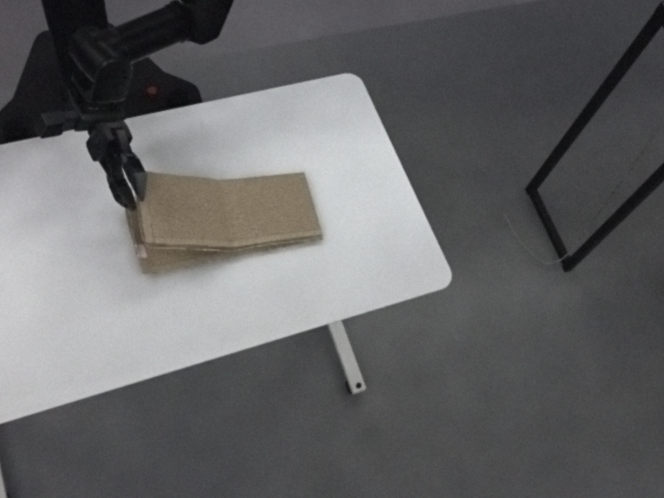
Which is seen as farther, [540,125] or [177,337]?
[540,125]

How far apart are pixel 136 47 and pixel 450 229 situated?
1422 mm

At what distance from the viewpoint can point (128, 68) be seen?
57.74 inches

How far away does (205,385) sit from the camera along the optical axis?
2.273 m

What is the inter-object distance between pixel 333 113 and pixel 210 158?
31.5 cm

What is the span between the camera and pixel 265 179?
167.6cm

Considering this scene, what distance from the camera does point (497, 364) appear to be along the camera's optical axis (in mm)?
2441

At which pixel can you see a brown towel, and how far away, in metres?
(194, 217), 1.560 metres

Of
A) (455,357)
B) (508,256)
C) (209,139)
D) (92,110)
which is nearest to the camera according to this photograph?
(209,139)

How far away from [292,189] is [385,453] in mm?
967

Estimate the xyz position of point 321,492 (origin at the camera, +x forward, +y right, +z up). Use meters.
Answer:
(2.187, -0.029, -0.693)

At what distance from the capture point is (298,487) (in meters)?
2.184

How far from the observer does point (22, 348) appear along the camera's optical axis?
1.461 metres

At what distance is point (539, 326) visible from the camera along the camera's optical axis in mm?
2523

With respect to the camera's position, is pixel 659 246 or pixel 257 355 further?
pixel 659 246

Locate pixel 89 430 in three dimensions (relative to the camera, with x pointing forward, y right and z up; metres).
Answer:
(2.167, -0.682, -0.512)

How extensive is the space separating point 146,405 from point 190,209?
2.898 ft

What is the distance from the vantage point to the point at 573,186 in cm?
279.3
